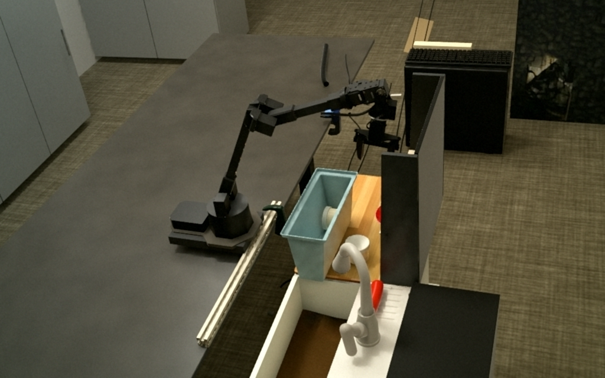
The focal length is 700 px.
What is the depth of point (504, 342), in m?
2.304
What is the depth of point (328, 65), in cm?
255.1
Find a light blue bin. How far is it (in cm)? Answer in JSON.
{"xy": [321, 192], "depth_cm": 169.3}
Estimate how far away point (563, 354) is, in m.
2.241
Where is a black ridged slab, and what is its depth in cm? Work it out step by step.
Position in the image: (424, 56)
Endpoints: (407, 55), (512, 59)
Size in pixels = sqrt((512 - 407)^2 + (59 - 55)^2) = 105 px
Physical size: about 44.6 cm
Distance = focal length * physical size / size in pixels = 700 * 44.6 / 105 = 297.3 cm
